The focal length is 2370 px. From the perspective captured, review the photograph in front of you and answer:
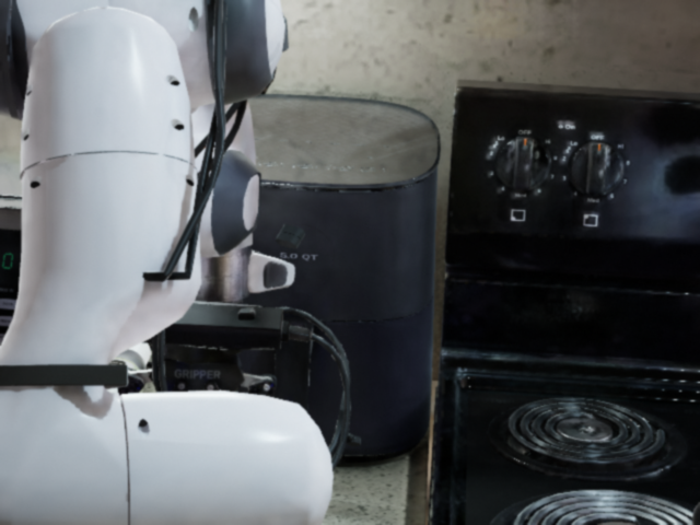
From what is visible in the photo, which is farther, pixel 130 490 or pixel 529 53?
pixel 529 53

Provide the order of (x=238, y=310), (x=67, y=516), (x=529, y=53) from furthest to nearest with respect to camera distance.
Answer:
(x=529, y=53) → (x=238, y=310) → (x=67, y=516)

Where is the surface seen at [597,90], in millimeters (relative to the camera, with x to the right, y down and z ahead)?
(247, -172, 2365)

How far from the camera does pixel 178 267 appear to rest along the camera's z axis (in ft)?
4.728

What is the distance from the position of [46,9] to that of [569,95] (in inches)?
35.63

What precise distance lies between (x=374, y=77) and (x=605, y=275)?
0.318m

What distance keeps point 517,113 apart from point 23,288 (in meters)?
0.986

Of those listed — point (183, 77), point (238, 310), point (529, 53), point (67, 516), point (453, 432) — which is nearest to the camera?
point (67, 516)

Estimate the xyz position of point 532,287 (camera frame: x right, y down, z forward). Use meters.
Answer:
(0.184, 0.025, 2.395)

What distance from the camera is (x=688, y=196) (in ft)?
7.711

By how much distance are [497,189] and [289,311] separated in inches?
14.11

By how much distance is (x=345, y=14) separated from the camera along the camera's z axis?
2.444 metres

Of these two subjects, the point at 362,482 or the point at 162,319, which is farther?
the point at 362,482

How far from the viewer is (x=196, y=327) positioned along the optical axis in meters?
1.985

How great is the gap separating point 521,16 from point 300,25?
0.228 m

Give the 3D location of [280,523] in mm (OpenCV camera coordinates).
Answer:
(-42, 156, 1418)

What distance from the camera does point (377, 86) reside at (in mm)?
2467

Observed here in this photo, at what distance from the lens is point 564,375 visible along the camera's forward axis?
239.6cm

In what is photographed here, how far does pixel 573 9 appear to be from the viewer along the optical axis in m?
2.429

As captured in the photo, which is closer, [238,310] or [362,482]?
[238,310]

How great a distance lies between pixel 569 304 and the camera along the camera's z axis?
239.9 cm

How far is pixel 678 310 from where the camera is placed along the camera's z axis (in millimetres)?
2394

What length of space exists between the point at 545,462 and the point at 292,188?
364 mm
